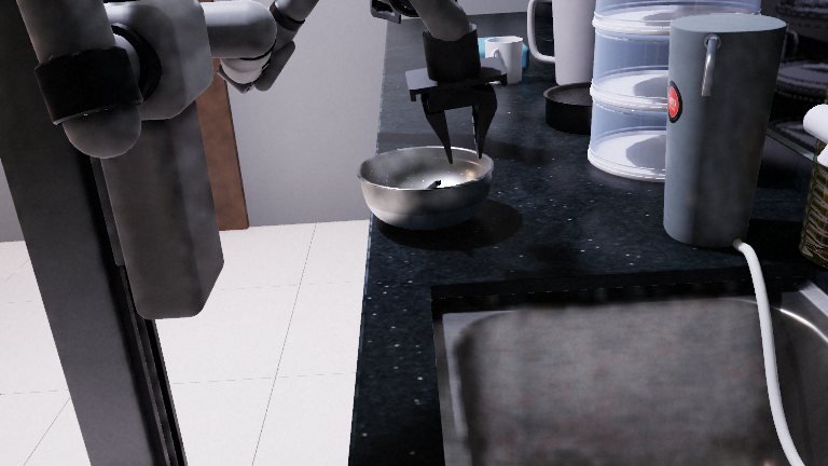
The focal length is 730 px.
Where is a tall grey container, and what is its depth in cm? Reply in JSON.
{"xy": [702, 119], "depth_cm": 79.5}
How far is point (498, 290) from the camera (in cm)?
81.7
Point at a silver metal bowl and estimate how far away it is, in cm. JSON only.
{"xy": [403, 187], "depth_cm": 103.8}
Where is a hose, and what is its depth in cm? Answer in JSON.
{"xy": [764, 316], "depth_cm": 77.2}
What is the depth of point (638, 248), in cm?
86.8
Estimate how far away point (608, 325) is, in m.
0.82
